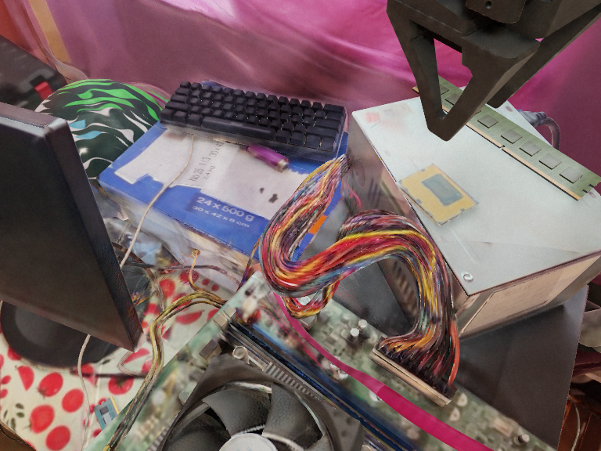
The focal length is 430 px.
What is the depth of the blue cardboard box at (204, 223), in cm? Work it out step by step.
Real size ≈ 7.3 cm
Edge pixels: (195, 242), (217, 199)
Size in the image = √((217 − 195)² + (242 − 199)²) = 48 px
Distance = focal length × real size / size in the image = 430 × 7.3 / 48 = 65.4 cm
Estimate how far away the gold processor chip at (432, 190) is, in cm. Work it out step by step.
Real size ≈ 3.7 cm
Edge pixels: (414, 173), (459, 215)
Size in the image = √((459 − 414)² + (215 − 173)²) = 62 px
Distance = focal length × real size / size in the image = 430 × 3.7 / 62 = 25.7 cm
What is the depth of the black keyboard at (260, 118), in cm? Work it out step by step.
Real size ≈ 28.7 cm
Edge pixels: (169, 101), (342, 135)
Size in the image = √((342 − 169)² + (135 − 101)²) = 176 px
Distance = focal length × real size / size in the image = 430 × 28.7 / 176 = 70.1 cm
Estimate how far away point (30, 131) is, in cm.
29.6
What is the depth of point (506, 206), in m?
0.25
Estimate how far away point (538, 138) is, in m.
0.28
